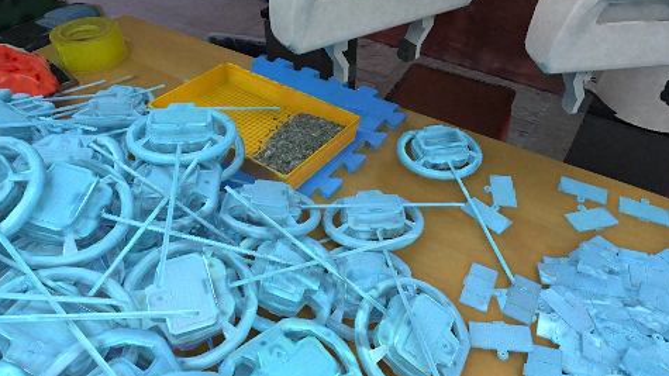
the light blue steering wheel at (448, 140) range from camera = 0.587 m
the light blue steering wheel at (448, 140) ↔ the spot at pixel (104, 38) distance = 0.578 m
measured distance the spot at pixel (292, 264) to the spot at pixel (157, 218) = 0.147 m
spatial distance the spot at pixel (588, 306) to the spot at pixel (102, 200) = 0.441 m
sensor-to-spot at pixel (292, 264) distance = 0.385 m
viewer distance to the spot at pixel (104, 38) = 0.730 m
